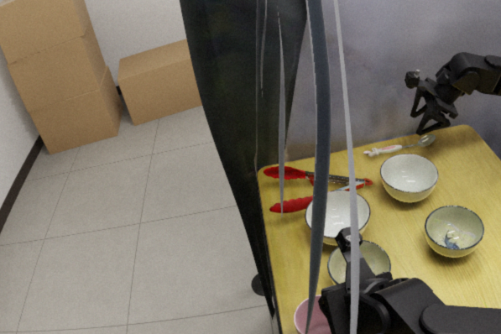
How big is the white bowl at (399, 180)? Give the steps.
Actual span ≈ 12.5 cm
Edge pixels: (380, 177), (437, 177)
Apparent span = 437 - 380 = 57 px
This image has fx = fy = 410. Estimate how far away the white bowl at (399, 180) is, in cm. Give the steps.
Distance from the camera = focal length × actual span / apparent span = 410 × 12.5 / 57 = 89.9 cm
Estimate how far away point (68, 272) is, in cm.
175.0
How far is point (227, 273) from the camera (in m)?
1.672
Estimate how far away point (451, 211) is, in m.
0.763
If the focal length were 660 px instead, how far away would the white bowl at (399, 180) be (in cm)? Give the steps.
Distance from the camera = focal length × actual span / apparent span = 660 × 12.5 / 57 = 144.7 cm
